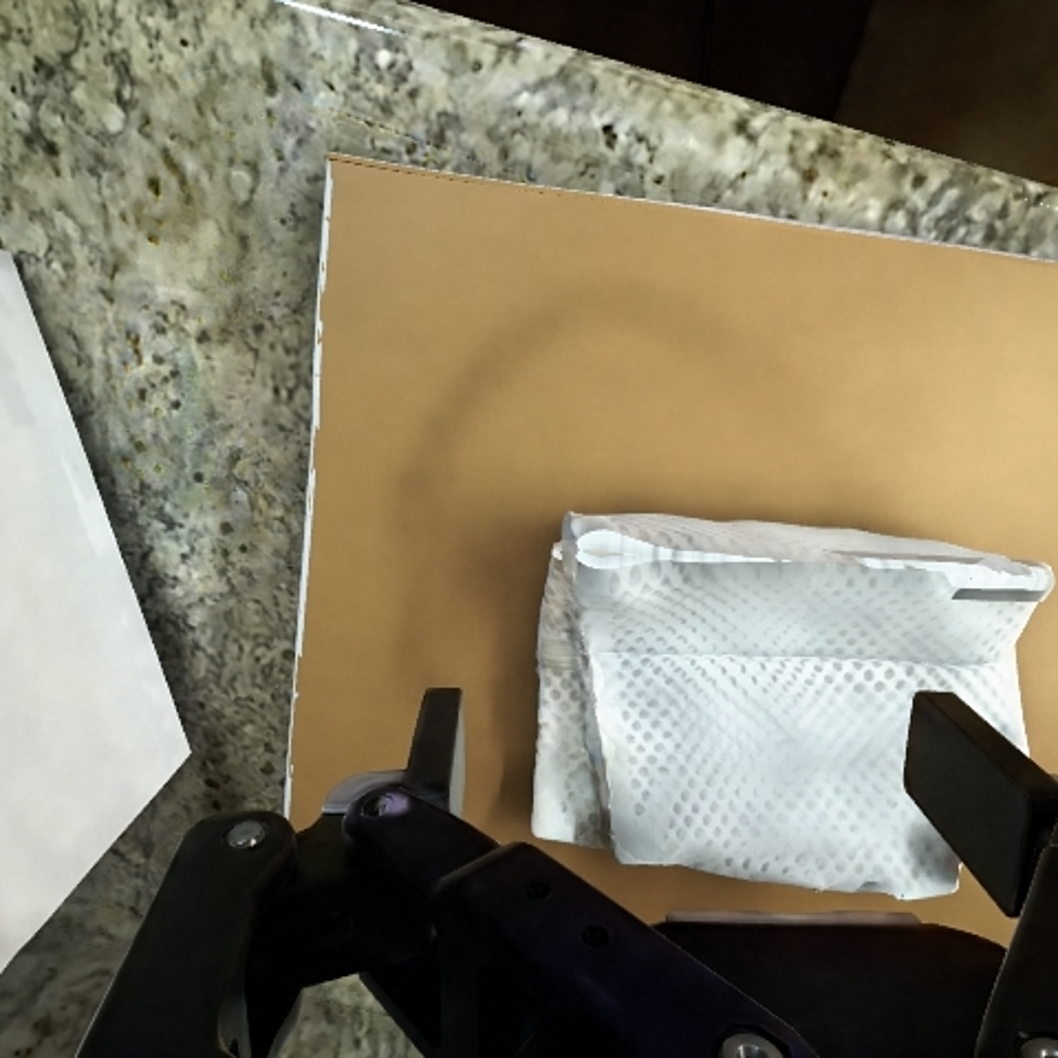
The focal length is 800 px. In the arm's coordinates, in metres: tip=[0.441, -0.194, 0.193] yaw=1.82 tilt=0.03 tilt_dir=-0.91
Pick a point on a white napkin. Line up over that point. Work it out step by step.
White napkin: pixel (737, 691)
Where the gripper would land: (623, 551)
Gap right in the picture ≈ 0.046 m
Gap up in the picture ≈ -0.058 m
Picture right, in the arm's axes = (cos(yaw), sin(yaw)) = (cos(1.82), sin(1.82)) = (-0.247, 0.969)
Picture up, in the arm's axes = (-sin(yaw), cos(yaw)) = (-0.969, -0.247)
Move = gap right × picture right + gap up × picture up = 0.046 × (-0.247, 0.969) + (-0.058) × (-0.969, -0.247) = (0.045, 0.059) m
Target = tip + move = (0.441, -0.194) + (0.045, 0.059) = (0.486, -0.135) m
Length of the move = √(0.045² + 0.059²) = 0.074 m
Lined up before the move (within 0.02 m)? 0.074 ≥ 0.02, so no
